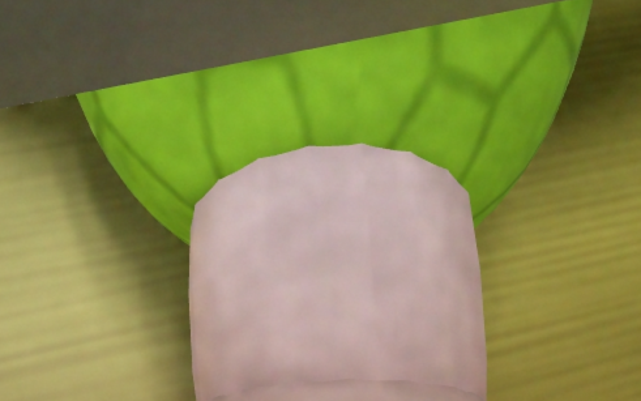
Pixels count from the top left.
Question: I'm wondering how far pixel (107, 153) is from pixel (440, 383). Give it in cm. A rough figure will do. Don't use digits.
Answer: seven centimetres

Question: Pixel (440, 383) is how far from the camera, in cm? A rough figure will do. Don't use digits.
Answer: fifteen centimetres

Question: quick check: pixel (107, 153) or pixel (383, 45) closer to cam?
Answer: pixel (383, 45)

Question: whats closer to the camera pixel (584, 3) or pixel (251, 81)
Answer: pixel (251, 81)

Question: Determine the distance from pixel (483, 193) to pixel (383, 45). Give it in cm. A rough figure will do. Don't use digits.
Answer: four centimetres

